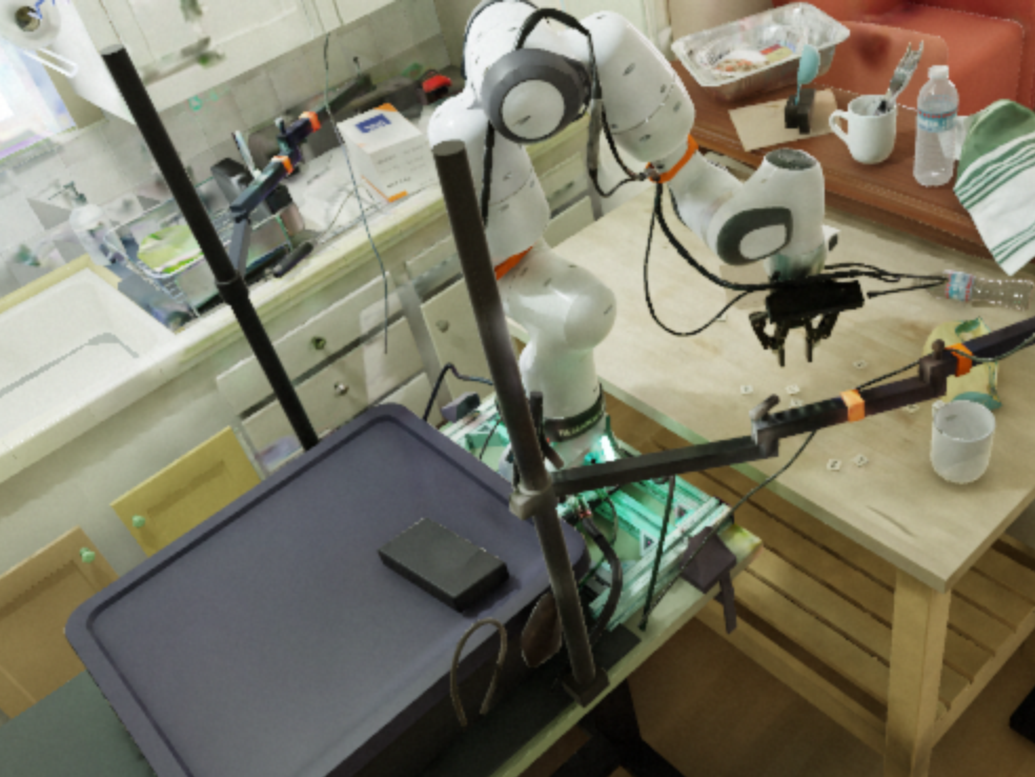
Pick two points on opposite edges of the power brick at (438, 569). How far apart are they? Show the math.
Physical size ≈ 8.2 cm
Endpoints: (425, 591), (460, 537)
Size in the image = √((460 − 425)² + (591 − 537)²) = 64 px
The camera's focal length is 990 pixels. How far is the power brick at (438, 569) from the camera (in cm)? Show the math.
Depth = focal length × physical size / size in the image = 990 × 8.2 / 64 = 126.8 cm
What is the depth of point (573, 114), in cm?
109.4
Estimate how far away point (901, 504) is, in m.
1.41
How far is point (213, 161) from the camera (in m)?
2.50
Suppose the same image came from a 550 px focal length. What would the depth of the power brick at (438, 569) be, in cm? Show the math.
Depth = focal length × physical size / size in the image = 550 × 8.2 / 64 = 70.5 cm
